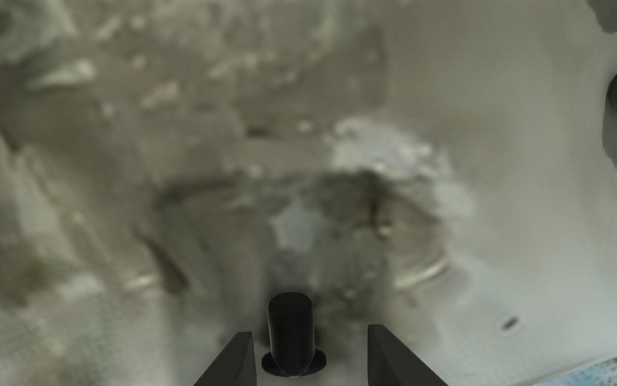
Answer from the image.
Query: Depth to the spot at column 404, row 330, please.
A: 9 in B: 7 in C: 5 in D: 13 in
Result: C
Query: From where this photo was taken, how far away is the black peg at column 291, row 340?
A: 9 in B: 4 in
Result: B
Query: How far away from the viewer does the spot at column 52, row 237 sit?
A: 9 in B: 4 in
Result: B
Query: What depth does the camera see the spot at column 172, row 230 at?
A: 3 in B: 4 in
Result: B
